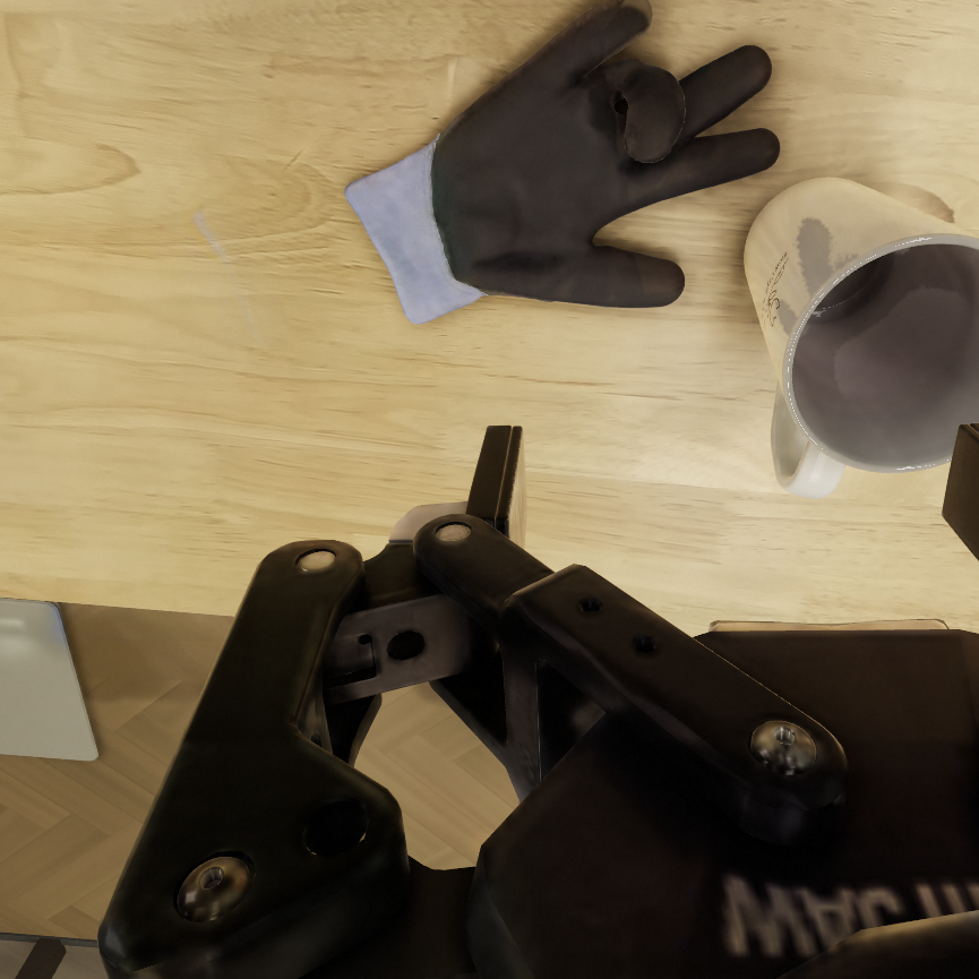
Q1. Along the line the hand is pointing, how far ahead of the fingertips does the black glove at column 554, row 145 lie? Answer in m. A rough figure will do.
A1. 0.20

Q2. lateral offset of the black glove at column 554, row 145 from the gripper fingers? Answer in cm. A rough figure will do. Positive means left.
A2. +4

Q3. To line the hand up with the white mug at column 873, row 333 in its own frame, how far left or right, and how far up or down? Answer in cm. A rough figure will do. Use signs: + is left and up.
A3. -10, -3

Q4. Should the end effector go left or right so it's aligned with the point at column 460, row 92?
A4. left

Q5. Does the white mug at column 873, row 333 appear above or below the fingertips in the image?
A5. Above.

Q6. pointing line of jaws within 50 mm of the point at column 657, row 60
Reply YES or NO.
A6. NO.

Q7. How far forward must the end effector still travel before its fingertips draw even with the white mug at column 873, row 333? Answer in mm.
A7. 178

